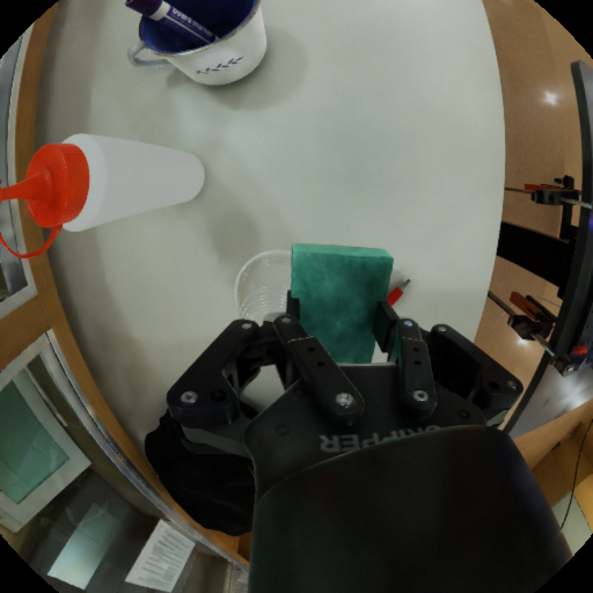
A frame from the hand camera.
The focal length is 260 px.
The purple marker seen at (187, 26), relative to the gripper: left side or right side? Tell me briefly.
Easy: left.

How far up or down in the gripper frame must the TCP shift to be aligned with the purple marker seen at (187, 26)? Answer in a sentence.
I'd say 22.8 cm up.

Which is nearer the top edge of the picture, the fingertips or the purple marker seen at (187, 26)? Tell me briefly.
The purple marker seen at (187, 26) is closer to the top edge than the fingertips.

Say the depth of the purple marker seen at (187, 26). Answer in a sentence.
It's 11.7 cm away.

